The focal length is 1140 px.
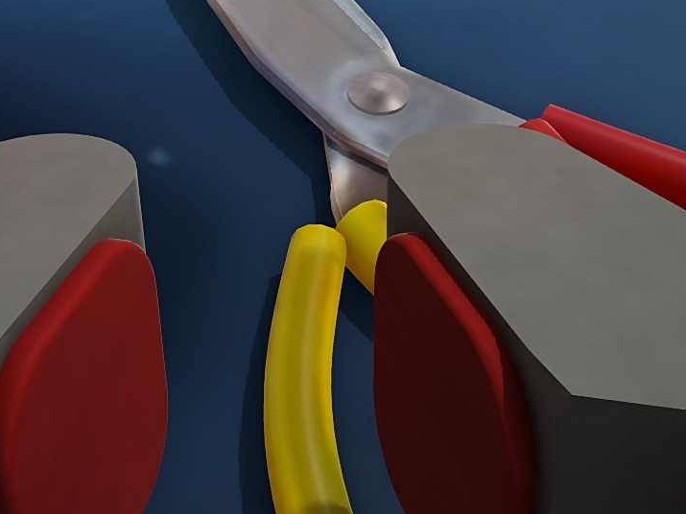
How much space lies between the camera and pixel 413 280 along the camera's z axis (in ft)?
0.329

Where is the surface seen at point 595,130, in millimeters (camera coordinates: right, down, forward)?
(42, -21, 192)

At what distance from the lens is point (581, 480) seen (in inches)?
3.33

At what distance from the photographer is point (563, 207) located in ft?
0.340

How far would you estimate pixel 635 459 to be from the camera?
0.083 metres

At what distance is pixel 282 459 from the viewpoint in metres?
0.147

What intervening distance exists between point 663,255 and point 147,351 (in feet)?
0.161

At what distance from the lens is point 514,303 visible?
9.1 centimetres

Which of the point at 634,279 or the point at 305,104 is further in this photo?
the point at 305,104

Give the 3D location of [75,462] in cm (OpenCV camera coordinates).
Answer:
(-2.3, 1.8, 9.7)

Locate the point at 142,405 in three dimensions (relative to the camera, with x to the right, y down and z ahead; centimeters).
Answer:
(-2.0, 1.5, 11.2)

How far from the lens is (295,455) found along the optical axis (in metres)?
0.147

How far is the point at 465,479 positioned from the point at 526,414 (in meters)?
0.012

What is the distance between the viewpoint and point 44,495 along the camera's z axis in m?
0.092

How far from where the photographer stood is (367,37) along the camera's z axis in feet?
0.686

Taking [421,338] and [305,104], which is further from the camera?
[305,104]

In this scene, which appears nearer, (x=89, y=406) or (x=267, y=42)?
(x=89, y=406)

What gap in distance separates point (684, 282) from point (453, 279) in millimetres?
19

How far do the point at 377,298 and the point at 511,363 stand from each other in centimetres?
2.6

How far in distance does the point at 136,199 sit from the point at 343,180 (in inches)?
3.15

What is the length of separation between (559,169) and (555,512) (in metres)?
0.036
